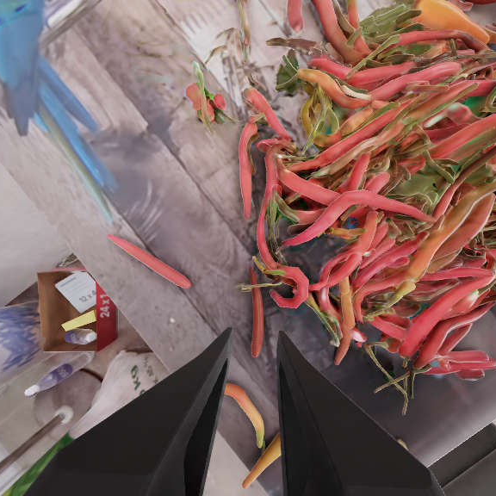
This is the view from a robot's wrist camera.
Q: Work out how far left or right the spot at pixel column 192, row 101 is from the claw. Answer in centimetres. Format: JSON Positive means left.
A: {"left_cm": 4.8}
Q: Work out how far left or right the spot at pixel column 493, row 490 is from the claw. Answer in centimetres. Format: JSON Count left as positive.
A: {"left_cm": -25.0}
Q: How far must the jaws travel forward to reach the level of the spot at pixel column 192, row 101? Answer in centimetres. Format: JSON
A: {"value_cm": 7.8}
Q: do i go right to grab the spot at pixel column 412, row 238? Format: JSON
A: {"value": true}
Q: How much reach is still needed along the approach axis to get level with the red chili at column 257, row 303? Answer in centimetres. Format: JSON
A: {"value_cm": 3.7}
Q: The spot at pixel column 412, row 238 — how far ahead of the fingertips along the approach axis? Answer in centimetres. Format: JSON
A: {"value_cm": 3.1}
